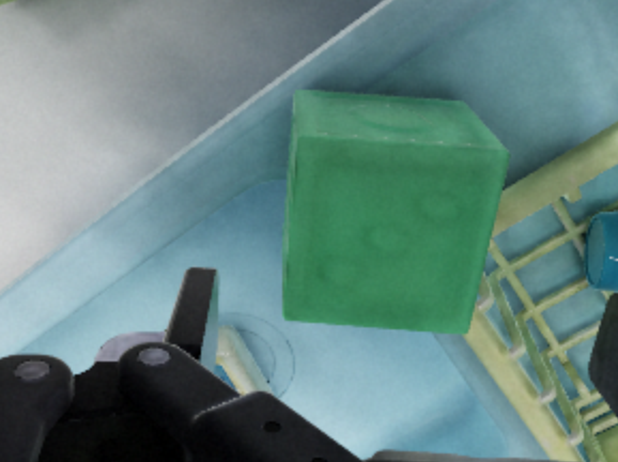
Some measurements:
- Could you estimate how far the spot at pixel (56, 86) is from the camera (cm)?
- 33.2 cm from the camera.
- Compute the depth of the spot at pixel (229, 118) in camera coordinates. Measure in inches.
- 9.7 in.
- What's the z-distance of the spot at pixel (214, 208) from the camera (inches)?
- The camera is 10.0 in from the spot at pixel (214, 208).
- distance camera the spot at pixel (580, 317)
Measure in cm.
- 34.1 cm from the camera.
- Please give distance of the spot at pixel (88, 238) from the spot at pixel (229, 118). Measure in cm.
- It comes to 6.6 cm.
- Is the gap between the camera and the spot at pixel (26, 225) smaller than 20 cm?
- Nope
